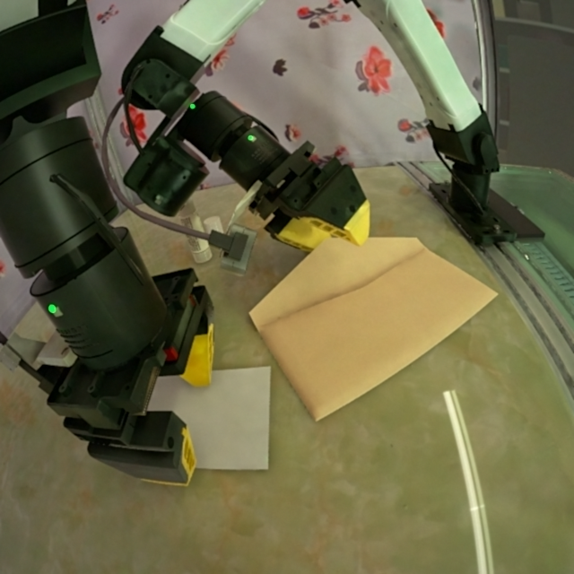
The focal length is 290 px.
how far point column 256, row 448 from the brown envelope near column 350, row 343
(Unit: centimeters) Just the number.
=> 10.9
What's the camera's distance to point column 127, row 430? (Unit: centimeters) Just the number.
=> 11.0
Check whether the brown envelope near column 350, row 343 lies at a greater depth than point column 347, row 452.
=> Yes
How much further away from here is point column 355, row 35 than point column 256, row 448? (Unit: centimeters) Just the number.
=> 29.6
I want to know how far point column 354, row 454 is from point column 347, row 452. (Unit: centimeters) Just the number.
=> 0.5
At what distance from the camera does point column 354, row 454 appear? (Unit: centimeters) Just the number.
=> 16.1
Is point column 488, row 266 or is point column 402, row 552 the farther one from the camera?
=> point column 488, row 266
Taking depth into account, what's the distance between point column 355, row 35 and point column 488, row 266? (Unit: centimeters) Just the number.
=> 57.6
